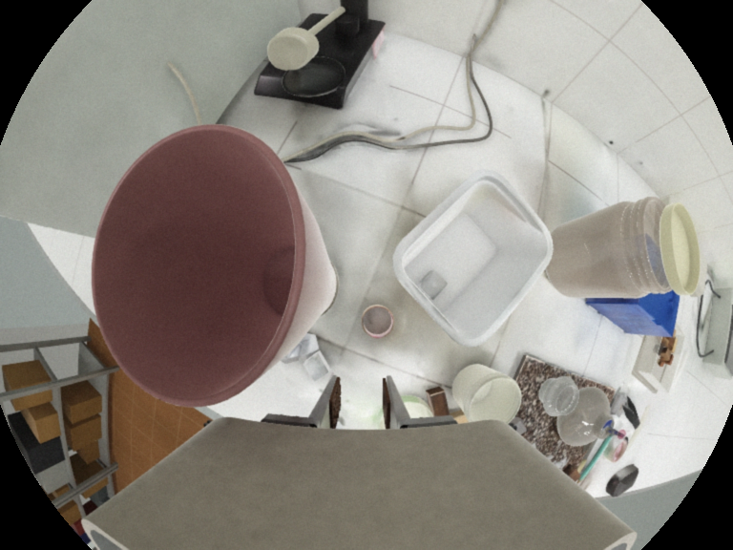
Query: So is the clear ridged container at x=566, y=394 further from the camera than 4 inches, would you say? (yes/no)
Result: Yes.
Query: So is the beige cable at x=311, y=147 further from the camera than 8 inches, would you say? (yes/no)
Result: Yes.
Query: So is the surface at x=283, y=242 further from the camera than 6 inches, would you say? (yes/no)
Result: Yes.
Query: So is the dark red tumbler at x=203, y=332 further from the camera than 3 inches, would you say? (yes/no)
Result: Yes.
